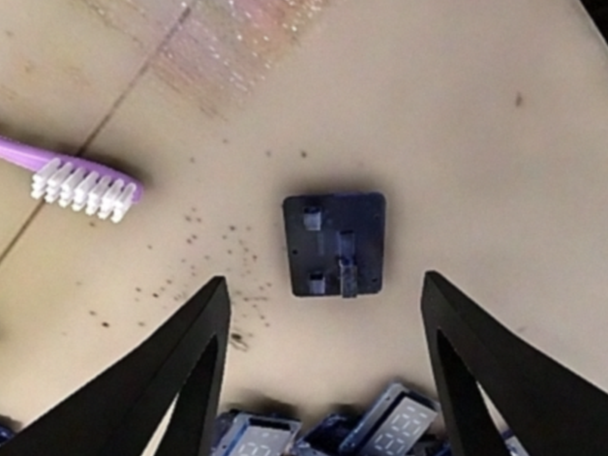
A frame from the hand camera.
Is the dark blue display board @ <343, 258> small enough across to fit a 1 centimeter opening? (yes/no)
no
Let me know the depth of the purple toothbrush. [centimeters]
10.4
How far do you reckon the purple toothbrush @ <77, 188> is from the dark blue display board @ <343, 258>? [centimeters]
8.3
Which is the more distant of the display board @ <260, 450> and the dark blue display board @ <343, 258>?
display board
